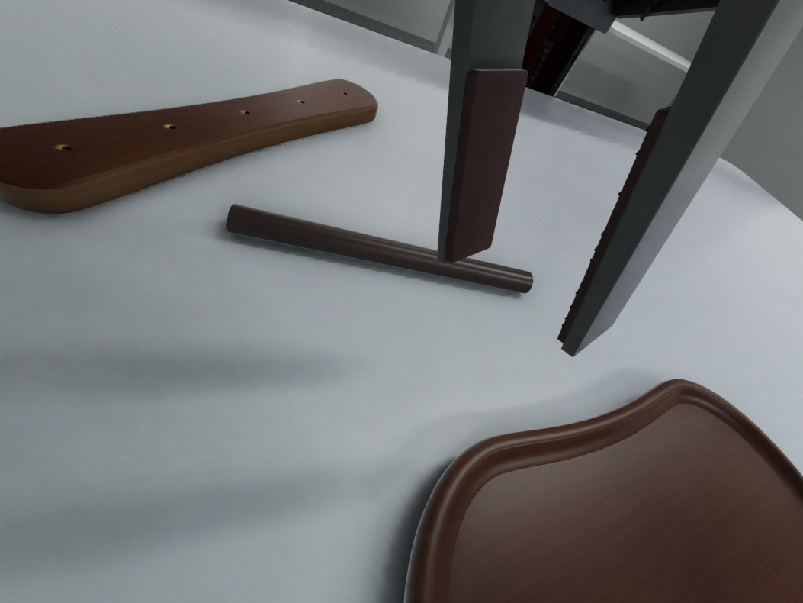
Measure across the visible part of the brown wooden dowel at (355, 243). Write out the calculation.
Physical size ~ 17.6 cm
Edges: (227, 217), (532, 280)
Size in the image = sqrt((532 - 227)**2 + (280 - 217)**2) = 311 px
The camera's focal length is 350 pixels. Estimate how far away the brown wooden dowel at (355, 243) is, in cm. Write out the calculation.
Depth = focal length * physical size / size in the image = 350 * 17.6 / 311 = 19.8 cm
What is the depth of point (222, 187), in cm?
19.5
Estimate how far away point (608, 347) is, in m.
0.233
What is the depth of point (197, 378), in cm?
13.2
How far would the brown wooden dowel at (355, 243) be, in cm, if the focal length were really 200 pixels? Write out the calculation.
Depth = focal length * physical size / size in the image = 200 * 17.6 / 311 = 11.3 cm
